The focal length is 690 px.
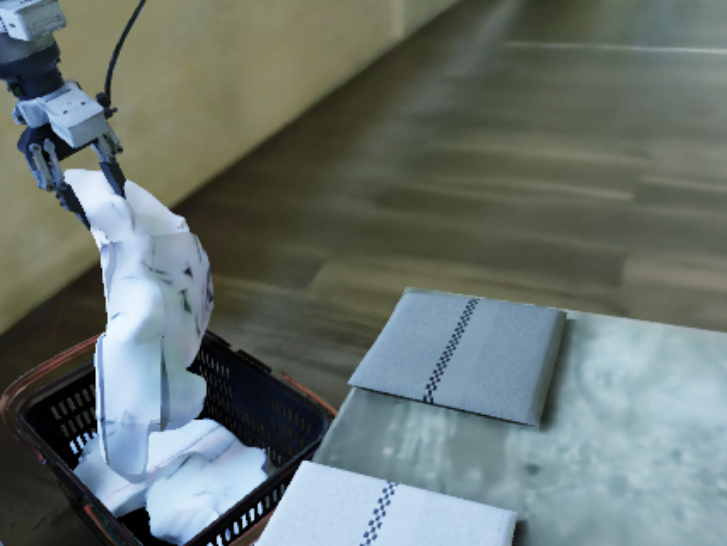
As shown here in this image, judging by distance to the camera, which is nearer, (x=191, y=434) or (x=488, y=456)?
(x=488, y=456)

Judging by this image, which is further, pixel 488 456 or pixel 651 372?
pixel 651 372

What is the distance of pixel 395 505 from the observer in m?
0.447

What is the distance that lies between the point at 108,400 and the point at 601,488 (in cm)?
59.0

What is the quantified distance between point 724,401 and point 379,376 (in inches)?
10.07

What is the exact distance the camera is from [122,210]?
79.0 cm

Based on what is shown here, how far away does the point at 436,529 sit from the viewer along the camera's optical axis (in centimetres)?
43.1

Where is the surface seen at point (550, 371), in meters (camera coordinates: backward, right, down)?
(-0.547, 0.145, 0.076)

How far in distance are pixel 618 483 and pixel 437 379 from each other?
14.4 centimetres

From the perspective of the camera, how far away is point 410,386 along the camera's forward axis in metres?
0.535

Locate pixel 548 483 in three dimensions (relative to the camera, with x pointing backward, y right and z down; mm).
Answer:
(-467, 122, 139)

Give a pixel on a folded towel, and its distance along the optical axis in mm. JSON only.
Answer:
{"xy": [418, 359], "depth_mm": 560}

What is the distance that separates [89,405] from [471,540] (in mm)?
685

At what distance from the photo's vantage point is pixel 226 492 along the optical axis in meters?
0.885

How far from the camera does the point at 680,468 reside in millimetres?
472

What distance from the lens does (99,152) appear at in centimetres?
77.1

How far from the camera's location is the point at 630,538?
429 mm

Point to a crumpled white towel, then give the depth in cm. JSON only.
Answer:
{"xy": [178, 306], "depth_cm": 83.7}

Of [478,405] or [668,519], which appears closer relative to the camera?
[668,519]
